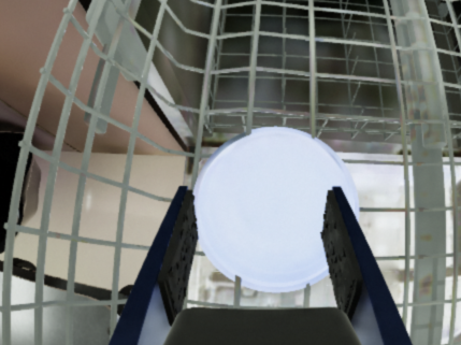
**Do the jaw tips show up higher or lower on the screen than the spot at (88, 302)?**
Higher.

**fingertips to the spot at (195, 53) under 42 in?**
Yes.

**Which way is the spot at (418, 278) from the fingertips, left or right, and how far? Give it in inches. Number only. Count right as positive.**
5.2

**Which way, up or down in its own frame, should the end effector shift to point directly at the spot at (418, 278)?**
down

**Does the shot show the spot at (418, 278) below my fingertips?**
Yes.

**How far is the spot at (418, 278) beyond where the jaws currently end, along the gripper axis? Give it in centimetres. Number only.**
5.8

